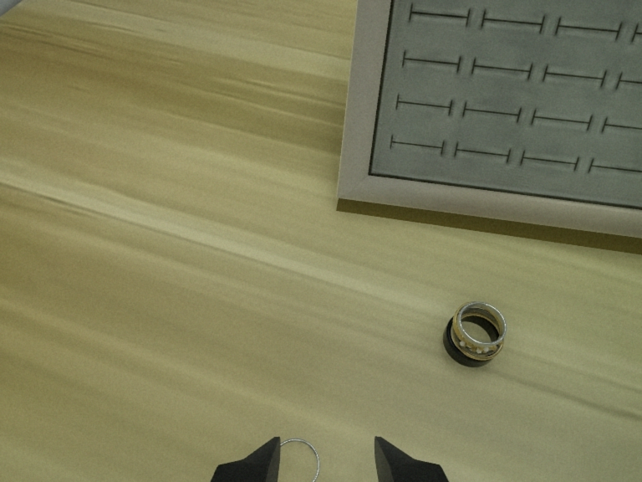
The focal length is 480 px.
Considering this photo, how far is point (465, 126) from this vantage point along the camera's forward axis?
22.2 centimetres

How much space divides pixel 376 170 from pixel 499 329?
0.307 ft

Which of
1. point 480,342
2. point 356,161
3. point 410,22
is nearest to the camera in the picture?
point 480,342

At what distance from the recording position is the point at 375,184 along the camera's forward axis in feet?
0.771

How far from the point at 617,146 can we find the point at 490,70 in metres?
0.068

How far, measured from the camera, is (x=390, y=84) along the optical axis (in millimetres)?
219

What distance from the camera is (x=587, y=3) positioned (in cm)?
19.6

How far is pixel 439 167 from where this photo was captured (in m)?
0.231

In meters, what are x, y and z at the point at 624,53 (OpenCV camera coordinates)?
(0.128, -0.079, 0.201)

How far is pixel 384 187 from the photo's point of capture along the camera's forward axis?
23.5cm

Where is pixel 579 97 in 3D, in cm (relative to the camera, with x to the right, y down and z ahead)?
(11.4, -6.3, 21.0)

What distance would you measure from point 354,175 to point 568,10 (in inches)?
4.45

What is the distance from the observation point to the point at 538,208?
227mm

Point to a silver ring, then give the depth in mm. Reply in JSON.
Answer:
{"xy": [501, 315], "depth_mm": 195}

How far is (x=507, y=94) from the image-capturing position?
0.214 metres

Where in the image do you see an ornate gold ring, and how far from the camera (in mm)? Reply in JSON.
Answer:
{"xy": [477, 350], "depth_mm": 191}

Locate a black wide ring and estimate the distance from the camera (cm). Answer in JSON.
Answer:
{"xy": [452, 351], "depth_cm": 20.0}

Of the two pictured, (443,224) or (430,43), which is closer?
(430,43)

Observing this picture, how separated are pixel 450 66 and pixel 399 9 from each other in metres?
0.033
